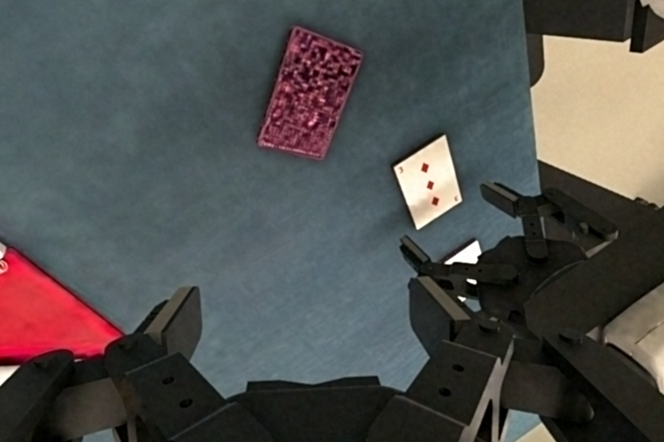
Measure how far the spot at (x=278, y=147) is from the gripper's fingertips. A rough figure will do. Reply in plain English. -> approx 0.15 m
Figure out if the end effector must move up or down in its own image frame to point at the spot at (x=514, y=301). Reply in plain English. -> Down, in the image.
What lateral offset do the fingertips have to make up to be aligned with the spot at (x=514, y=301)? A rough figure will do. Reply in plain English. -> Roughly 0.15 m to the right.
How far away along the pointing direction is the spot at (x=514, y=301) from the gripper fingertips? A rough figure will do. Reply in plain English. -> That'd be 0.09 m.
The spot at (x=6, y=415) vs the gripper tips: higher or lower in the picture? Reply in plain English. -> In the picture, the spot at (x=6, y=415) appears lower than the gripper tips.
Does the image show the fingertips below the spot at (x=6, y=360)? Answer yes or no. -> No.
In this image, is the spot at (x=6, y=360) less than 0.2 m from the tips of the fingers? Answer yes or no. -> No
